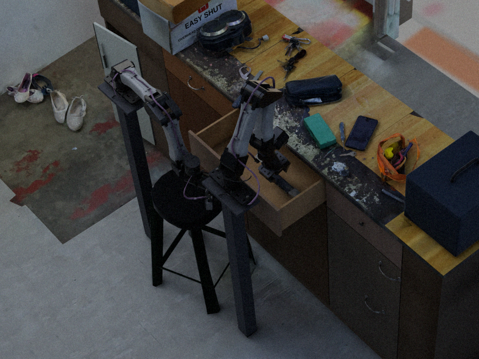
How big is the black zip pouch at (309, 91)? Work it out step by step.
Real size ≈ 22.0 cm
Edge pixels: (284, 95), (341, 87)
Size in the image = √((341 − 284)² + (95 − 87)²) = 58 px
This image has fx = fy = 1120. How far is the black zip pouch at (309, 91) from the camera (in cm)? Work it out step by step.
Distance = focal length × real size / size in the image = 1120 × 22.0 / 58 = 424.8 cm
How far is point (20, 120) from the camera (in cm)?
563.7
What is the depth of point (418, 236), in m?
3.848
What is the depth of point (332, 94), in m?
4.287
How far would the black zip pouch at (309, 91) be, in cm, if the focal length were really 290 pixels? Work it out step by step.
Distance = focal length × real size / size in the image = 290 × 22.0 / 58 = 110.0 cm
